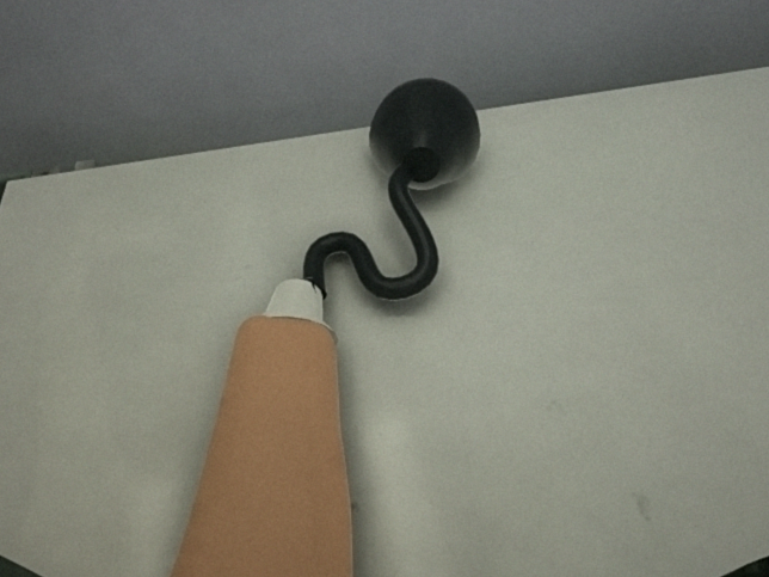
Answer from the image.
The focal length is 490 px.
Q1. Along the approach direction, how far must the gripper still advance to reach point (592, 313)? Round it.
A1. 0.14 m.

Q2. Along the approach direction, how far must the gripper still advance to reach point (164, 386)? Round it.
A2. 0.12 m.

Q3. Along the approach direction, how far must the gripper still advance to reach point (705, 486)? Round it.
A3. 0.10 m.

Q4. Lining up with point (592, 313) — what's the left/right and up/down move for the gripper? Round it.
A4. 0.10 m to the right, 0.02 m up.

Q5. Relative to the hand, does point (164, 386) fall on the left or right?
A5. Left.

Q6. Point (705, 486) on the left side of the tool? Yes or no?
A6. No.

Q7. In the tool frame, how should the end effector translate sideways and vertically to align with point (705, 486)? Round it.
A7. 0.12 m to the right, 0.03 m down.

